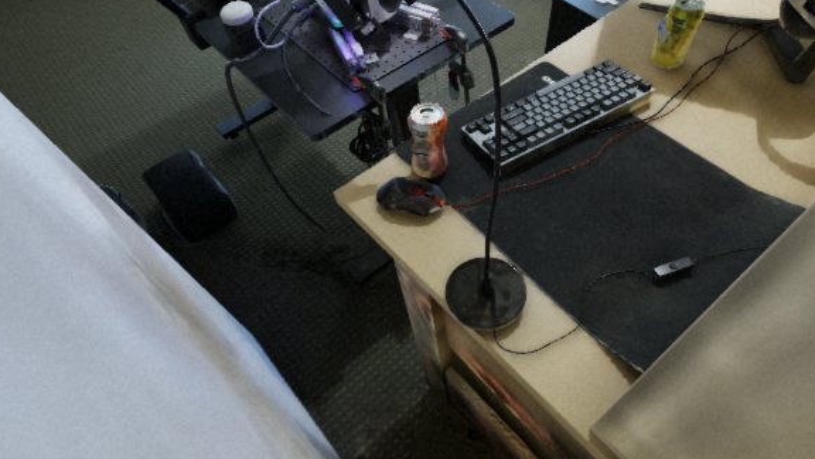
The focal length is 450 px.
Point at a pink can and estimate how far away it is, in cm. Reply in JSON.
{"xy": [429, 142], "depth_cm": 73.9}
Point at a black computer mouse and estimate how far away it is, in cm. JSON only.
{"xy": [389, 191], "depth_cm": 76.7}
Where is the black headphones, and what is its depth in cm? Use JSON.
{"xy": [810, 2], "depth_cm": 70.9}
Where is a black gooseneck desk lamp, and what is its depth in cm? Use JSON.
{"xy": [470, 301], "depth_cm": 66.7}
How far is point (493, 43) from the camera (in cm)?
230.2
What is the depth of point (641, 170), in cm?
79.4
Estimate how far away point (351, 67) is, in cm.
100.4
